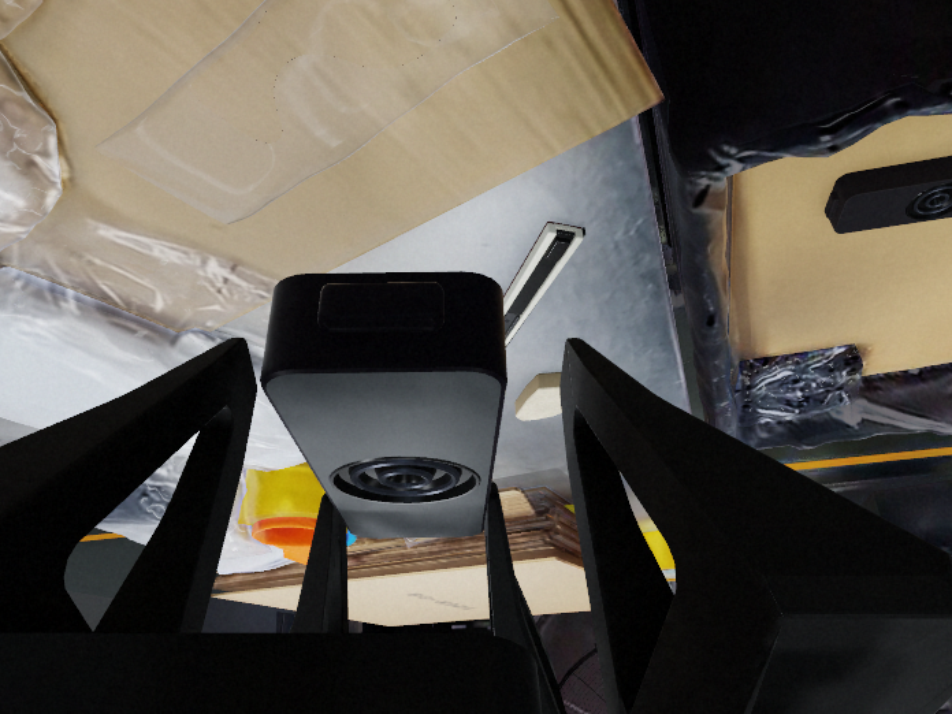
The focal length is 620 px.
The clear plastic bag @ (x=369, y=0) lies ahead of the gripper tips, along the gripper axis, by 10.6 centimeters.
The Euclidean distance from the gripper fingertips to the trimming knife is 20.4 centimeters.
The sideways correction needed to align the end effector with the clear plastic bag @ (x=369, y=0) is 1.5 centimeters left.
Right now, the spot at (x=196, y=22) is 16.5 centimeters from the gripper tips.
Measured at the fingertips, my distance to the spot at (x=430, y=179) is 17.0 centimeters.
